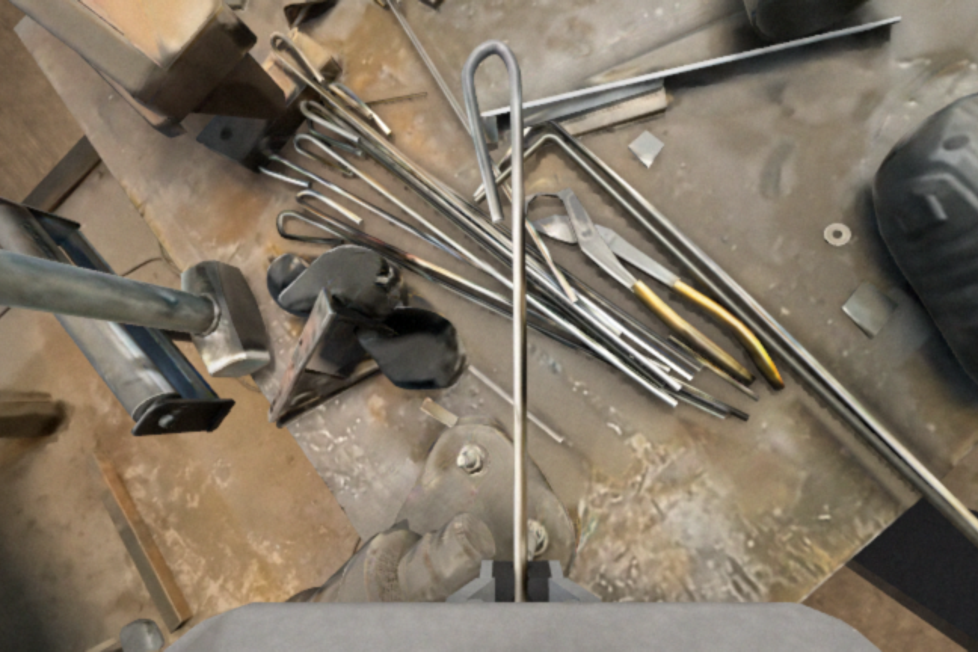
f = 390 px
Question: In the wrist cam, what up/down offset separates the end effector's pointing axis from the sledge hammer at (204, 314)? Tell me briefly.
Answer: Target offset 137 mm up.

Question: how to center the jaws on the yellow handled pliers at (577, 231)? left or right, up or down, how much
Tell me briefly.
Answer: The move is 52 mm right and 206 mm up.

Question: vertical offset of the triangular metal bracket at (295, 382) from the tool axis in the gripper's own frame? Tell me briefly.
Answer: Move 80 mm up.

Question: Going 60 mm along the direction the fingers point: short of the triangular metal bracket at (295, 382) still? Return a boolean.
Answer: true

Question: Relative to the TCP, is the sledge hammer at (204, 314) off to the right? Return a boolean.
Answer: false

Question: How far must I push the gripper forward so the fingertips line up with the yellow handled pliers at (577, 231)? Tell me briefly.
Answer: Around 134 mm forward.

